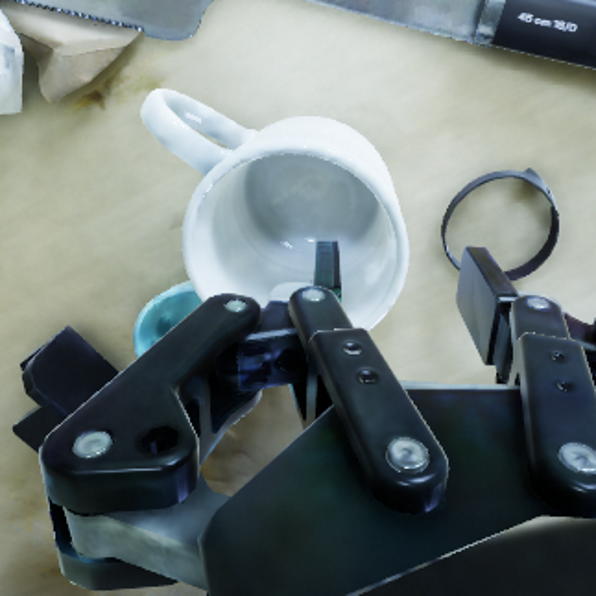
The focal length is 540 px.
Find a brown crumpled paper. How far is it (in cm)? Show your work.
Pixel: (74, 45)
Opposite edges: (46, 101), (67, 14)
Size in the image = sqrt((67 - 46)**2 + (101 - 14)**2) = 89 px
Real size ~ 4.1 cm
Depth = focal length * real size / size in the image = 540 * 4.1 / 89 = 24.9 cm
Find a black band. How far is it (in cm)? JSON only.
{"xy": [537, 183], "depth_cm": 25.9}
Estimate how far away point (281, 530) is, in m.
0.073
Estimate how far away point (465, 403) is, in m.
0.099
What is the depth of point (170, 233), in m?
0.301
